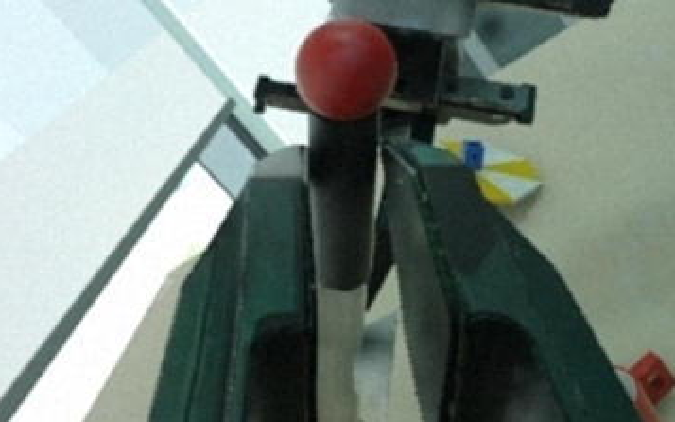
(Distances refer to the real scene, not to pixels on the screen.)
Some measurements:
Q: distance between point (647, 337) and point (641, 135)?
17.7 cm.
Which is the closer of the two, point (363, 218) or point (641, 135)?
Point (363, 218).
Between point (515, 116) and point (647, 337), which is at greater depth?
Point (647, 337).
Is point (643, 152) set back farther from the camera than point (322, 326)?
Yes.
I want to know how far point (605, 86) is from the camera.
50.6 cm.
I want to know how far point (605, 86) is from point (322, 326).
47.0 cm.
